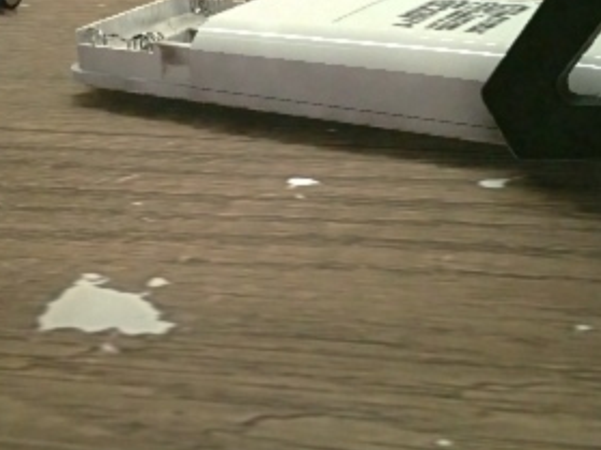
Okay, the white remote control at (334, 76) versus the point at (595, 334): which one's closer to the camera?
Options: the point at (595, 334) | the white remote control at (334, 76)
the point at (595, 334)

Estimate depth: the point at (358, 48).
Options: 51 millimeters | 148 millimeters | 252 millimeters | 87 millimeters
252 millimeters

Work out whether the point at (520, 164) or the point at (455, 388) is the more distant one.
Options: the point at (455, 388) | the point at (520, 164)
the point at (520, 164)

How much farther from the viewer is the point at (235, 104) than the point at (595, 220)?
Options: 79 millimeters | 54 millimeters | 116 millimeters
54 millimeters

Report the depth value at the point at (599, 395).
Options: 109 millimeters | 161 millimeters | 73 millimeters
161 millimeters

